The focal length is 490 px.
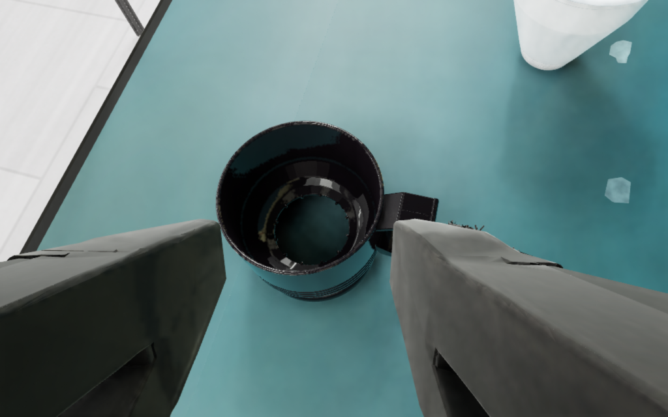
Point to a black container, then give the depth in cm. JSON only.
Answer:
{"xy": [352, 174], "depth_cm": 25.1}

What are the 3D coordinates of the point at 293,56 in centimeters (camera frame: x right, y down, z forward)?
(-2.7, -10.1, 32.6)

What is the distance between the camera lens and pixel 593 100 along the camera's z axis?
29.4 cm

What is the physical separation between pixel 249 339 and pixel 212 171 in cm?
10.4

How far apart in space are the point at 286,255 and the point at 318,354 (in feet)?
0.174

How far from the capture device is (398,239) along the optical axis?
0.253 ft

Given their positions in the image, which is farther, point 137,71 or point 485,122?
point 137,71

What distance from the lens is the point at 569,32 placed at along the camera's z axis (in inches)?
9.88

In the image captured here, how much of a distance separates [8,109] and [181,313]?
1475mm

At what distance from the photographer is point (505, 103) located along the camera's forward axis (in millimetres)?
298

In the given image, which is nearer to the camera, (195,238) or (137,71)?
(195,238)

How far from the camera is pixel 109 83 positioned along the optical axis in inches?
49.91

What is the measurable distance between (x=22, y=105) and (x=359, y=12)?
4.085 ft

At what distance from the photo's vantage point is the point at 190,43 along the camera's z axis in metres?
0.337

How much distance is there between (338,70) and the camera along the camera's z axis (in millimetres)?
317

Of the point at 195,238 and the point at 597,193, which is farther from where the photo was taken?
the point at 597,193

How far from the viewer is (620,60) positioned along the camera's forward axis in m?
0.304

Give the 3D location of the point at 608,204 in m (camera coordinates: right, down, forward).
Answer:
(0.150, -0.002, 0.268)
